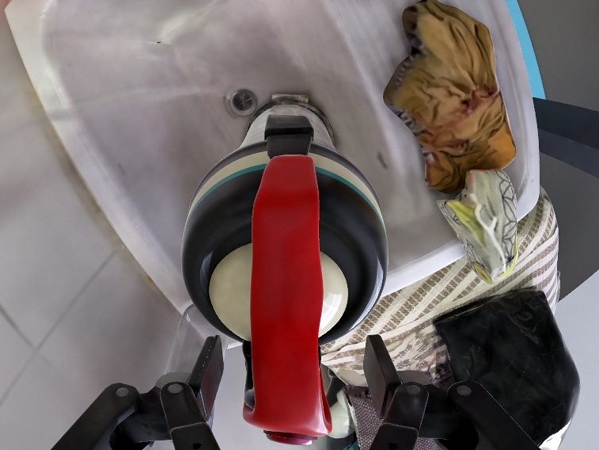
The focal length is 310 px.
Question: To line the hand up with the brown crumpled cloth at column 448, row 63, how far left or right, and how far up or down? In inches, please. Return JSON. Use signs: + is left and down.
Answer: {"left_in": -5.5, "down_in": -6.9}

Question: How far past the fingertips, in the pointing direction, is the brown crumpled cloth at column 448, row 63? In inches, please. Return JSON.
Answer: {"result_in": 4.9}

Question: What left-right and up-down translation of the end effector aligns it with the spot at pixel column 225, row 433, leaving depth alone? In inches, please. Return JSON. Use signs: + is left and down.
Answer: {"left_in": 3.1, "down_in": 9.0}

Question: Fingertips: closer than 1.1 inches to the spot at pixel column 298, row 207? Return JSON.
Answer: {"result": false}

